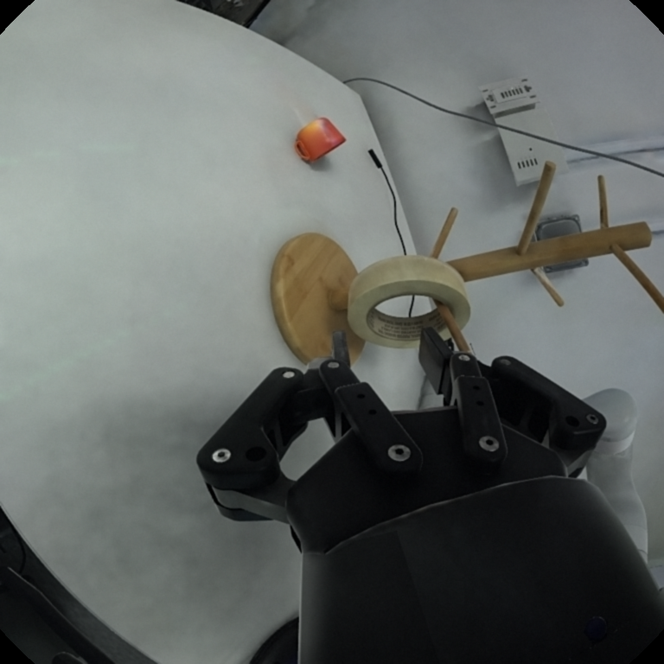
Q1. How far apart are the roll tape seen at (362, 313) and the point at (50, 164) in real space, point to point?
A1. ~28.2 cm

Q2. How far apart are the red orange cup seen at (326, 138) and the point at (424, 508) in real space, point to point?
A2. ~40.3 cm

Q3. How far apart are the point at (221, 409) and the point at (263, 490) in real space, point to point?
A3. ~16.5 cm

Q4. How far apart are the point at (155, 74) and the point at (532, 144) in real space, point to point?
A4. ~59.9 cm

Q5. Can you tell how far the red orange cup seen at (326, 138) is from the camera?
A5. ~33.7 cm

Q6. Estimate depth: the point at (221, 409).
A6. ~22.6 cm

